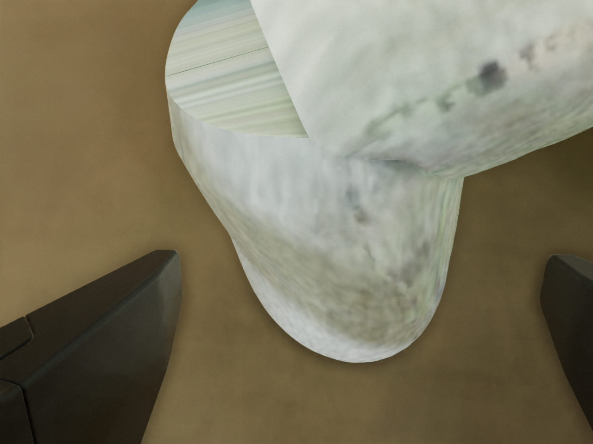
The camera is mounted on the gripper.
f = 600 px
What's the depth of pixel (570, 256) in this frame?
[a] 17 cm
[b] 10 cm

b

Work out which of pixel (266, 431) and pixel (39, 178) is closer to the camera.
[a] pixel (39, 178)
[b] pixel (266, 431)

b

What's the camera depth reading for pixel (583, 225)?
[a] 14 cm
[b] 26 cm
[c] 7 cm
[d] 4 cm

a

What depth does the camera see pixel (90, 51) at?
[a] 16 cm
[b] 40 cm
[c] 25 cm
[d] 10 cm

a

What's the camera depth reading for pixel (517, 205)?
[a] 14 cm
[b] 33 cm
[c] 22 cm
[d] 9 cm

a

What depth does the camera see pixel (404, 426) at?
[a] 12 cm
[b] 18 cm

a

